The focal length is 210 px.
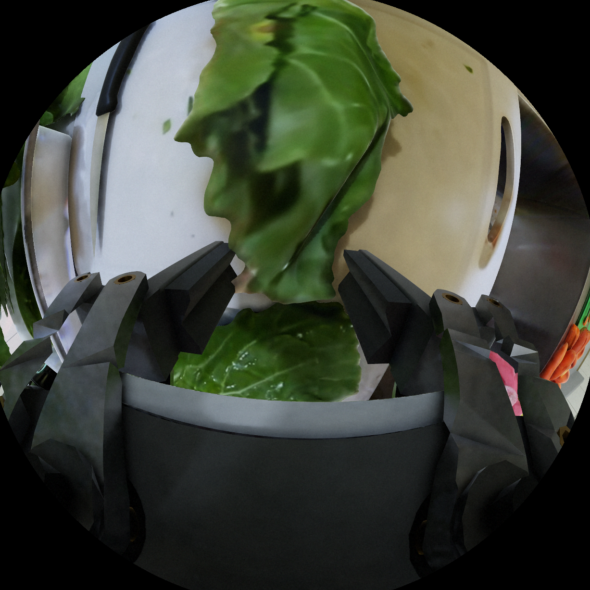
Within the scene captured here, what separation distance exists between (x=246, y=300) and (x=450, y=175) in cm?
17.4

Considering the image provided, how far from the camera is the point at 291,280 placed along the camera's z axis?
10.3cm

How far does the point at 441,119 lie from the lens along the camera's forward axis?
3.38 inches

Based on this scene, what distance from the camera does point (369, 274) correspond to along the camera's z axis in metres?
0.07

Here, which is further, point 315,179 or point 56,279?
point 56,279

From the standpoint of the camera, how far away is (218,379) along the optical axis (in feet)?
0.49

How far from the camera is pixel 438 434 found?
0.02m

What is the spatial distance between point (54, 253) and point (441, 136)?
347mm

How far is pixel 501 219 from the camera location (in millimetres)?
115

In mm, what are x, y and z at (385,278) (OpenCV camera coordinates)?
(30, -5, 66)

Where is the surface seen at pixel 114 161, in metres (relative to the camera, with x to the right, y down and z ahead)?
(-0.140, -0.105, 0.100)

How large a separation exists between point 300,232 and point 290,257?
0.042ft

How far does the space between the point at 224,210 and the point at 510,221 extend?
0.22m

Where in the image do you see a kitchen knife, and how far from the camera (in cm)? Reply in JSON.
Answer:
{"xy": [94, 207], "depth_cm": 10.8}

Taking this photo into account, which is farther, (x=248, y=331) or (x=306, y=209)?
(x=248, y=331)

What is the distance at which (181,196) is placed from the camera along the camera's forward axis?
0.12 meters

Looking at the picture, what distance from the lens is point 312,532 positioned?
0.009 meters

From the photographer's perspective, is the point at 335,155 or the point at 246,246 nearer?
the point at 335,155
